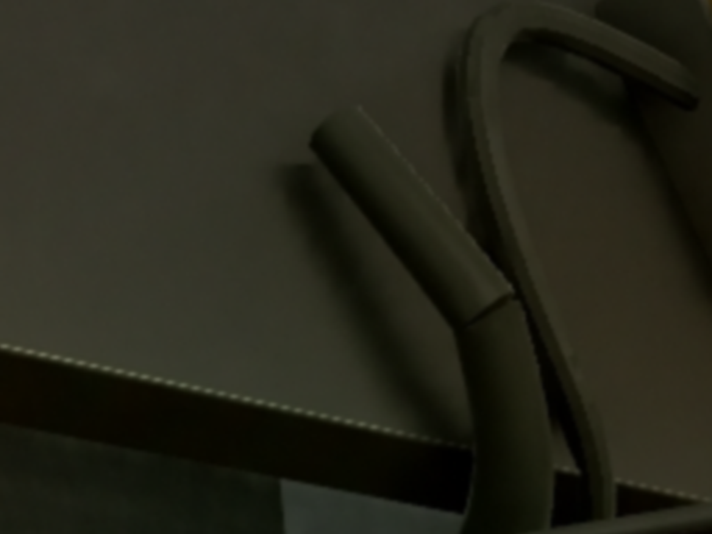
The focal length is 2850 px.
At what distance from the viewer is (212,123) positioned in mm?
514

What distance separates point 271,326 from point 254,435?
0.063 ft

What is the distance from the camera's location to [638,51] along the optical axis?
0.577 metres

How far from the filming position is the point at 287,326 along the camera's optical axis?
1.654 ft

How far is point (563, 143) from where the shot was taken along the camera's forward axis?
0.576 m

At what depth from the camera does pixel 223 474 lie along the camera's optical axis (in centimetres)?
164.3

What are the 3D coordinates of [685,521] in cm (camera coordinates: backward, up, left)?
(-47.7, -4.3, -5.5)

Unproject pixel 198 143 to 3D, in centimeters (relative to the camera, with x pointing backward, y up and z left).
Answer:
(-50.9, 2.2, 2.8)

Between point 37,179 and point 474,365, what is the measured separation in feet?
0.270

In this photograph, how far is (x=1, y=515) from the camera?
1.531m

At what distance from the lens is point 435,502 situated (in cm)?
53.3

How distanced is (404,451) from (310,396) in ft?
0.081

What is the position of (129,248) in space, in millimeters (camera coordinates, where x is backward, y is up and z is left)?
(-488, 3, 38)

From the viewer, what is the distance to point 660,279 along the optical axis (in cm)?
57.7

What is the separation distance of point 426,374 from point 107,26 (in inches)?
3.36

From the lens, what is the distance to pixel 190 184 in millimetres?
504
